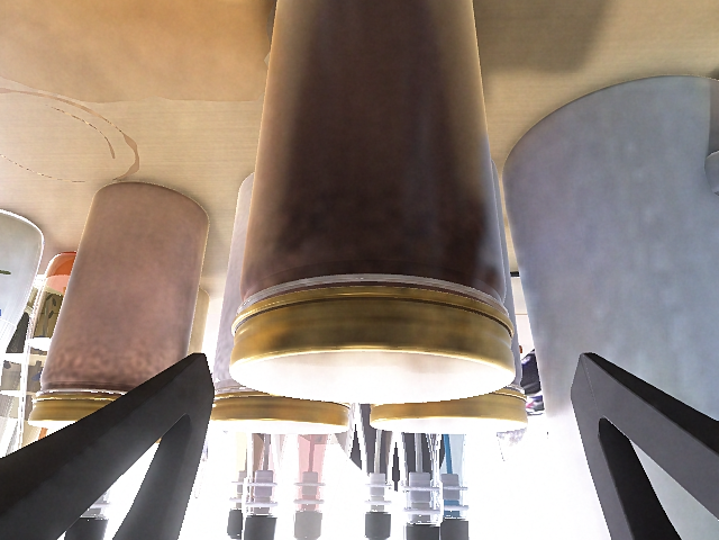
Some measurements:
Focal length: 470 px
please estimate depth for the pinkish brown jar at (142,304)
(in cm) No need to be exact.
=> Roughly 31 centimeters.
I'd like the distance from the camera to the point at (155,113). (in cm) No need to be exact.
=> Close to 28 centimeters.
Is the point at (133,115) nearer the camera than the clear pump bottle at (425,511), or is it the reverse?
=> I'd say the point at (133,115).
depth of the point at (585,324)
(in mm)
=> 230 millimeters or so.
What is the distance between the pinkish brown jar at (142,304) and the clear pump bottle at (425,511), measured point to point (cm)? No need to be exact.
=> That's roughly 26 centimeters.
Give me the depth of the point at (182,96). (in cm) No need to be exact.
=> Estimated at 27 centimeters.
